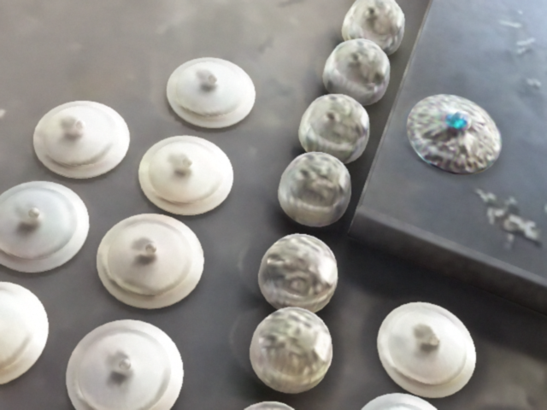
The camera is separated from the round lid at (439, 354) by 7.9 inches.
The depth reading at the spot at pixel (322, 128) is 8.9 inches.
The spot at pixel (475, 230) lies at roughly 8.2 inches from the camera.
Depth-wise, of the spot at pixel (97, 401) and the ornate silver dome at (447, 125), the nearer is the spot at pixel (97, 401).
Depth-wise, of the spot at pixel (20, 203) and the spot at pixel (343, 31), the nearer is the spot at pixel (20, 203).
